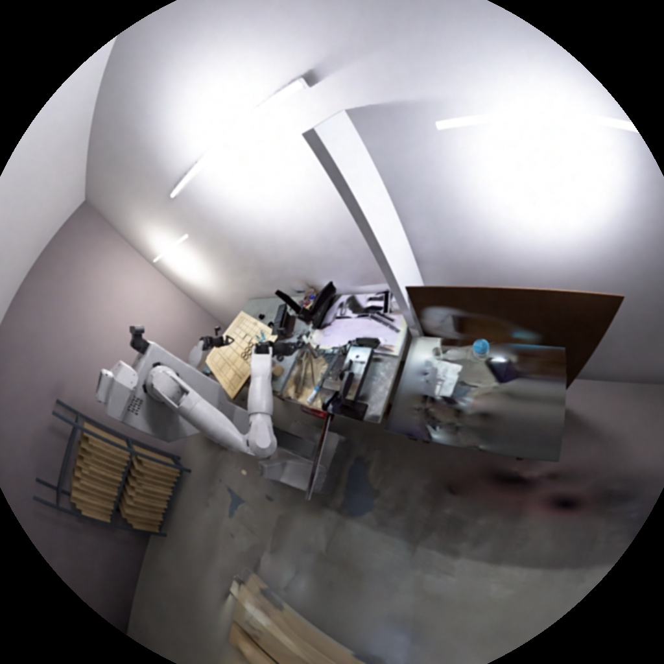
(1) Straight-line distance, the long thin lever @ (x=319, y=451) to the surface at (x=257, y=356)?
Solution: Roughly 48.9 centimeters
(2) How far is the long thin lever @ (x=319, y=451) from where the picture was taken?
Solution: Roughly 98.2 centimeters
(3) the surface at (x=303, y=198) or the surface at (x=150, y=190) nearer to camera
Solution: The surface at (x=303, y=198)
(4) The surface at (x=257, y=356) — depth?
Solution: Roughly 107.1 centimeters
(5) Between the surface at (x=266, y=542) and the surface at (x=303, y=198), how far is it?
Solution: Roughly 269.1 centimeters
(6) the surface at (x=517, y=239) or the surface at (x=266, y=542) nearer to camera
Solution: The surface at (x=517, y=239)
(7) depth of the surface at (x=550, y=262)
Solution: Roughly 75.4 centimeters
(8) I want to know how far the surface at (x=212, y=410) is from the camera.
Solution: Roughly 83.8 centimeters
